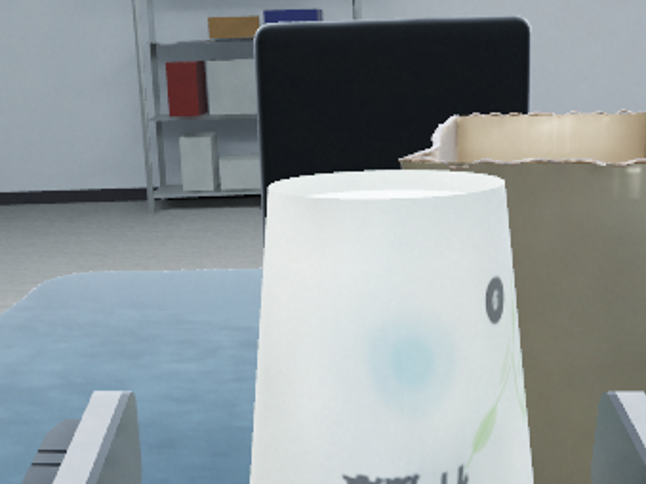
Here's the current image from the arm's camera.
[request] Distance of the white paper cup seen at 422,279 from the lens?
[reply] 7.8 inches.
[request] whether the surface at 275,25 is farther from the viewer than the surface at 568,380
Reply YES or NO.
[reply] YES.
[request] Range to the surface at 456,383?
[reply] 7.9 inches.
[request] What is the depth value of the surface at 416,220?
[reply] 7.7 inches.
